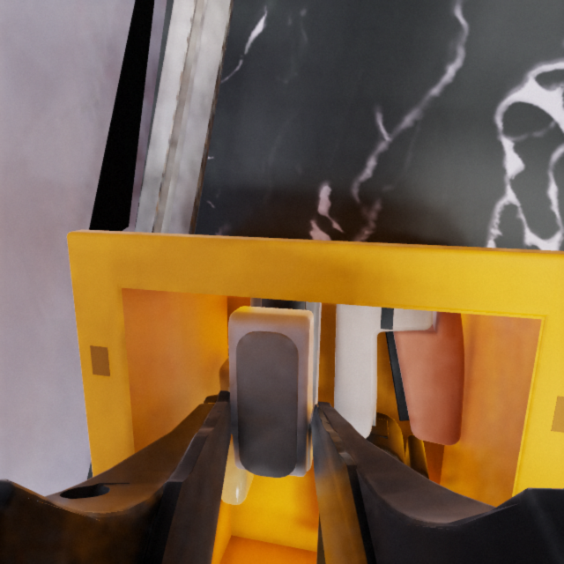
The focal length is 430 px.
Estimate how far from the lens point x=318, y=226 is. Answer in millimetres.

167 mm.

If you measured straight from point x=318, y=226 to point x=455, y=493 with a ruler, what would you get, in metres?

0.112 m.

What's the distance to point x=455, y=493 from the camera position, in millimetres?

72 mm.

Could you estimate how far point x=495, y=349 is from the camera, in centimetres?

11.3 cm.

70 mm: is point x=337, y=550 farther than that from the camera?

Yes.

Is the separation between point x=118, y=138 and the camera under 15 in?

Yes.

